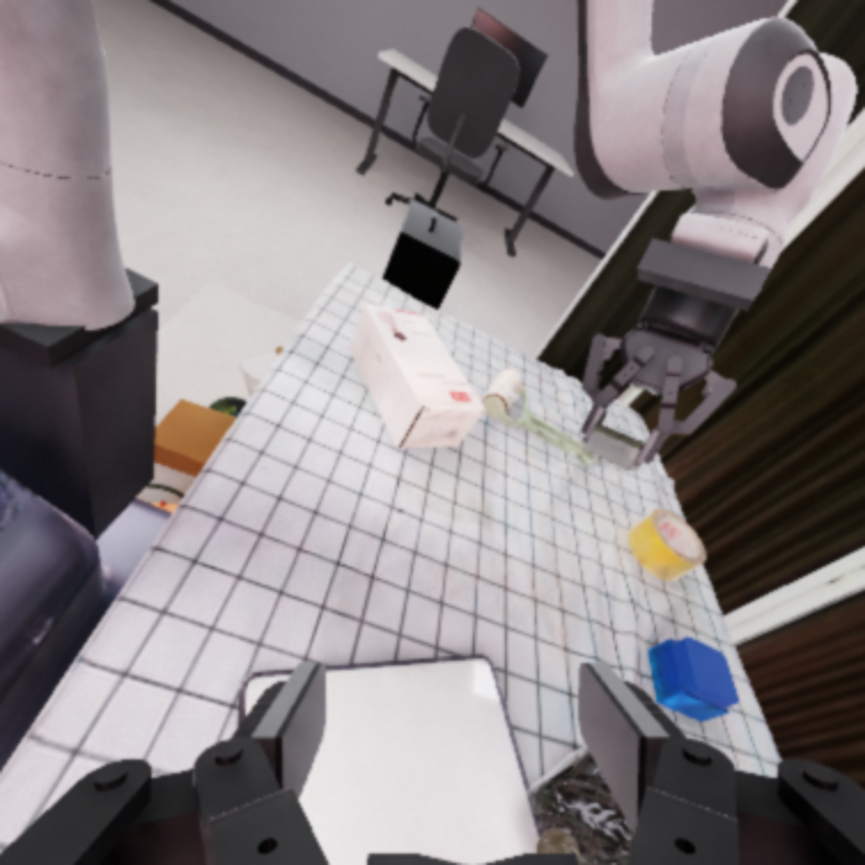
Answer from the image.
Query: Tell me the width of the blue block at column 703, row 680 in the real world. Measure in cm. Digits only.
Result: 8.6
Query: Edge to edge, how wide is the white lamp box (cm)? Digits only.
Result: 12.2
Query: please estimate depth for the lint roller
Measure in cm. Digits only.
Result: 69.8
